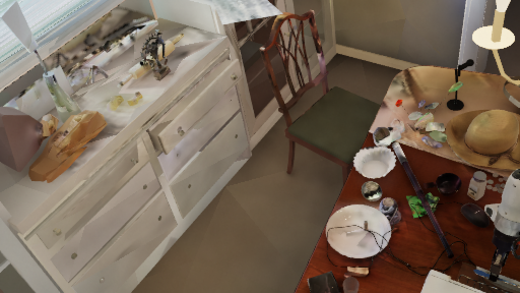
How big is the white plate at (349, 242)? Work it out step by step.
Physical span ≈ 22.0 cm
Opposite edges: (326, 231), (391, 231)
Span in the image = 391 - 326 = 65 px
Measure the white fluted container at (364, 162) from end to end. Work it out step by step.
Physical span ≈ 15.8 cm
Opposite edges: (353, 161), (395, 161)
Span in the image = 395 - 353 = 42 px
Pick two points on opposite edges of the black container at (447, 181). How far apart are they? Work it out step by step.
Physical span ≈ 7.5 cm
Opposite edges: (439, 192), (447, 173)
Span in the image = sqrt((447 - 439)^2 + (192 - 173)^2) = 21 px
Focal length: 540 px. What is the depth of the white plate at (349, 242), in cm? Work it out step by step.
Depth = focal length * physical span / span in the image = 540 * 22.0 / 65 = 182.8 cm
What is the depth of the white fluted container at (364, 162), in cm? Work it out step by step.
Depth = focal length * physical span / span in the image = 540 * 15.8 / 42 = 203.1 cm
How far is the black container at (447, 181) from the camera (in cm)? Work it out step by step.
Depth = focal length * physical span / span in the image = 540 * 7.5 / 21 = 192.9 cm
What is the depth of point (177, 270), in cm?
285.1
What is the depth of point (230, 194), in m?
3.161
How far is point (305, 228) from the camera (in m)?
2.915
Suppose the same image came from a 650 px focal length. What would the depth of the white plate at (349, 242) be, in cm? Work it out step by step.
Depth = focal length * physical span / span in the image = 650 * 22.0 / 65 = 220.0 cm
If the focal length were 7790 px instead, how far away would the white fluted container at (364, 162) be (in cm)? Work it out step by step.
Depth = focal length * physical span / span in the image = 7790 * 15.8 / 42 = 2930.5 cm
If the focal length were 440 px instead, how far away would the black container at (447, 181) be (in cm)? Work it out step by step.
Depth = focal length * physical span / span in the image = 440 * 7.5 / 21 = 157.1 cm
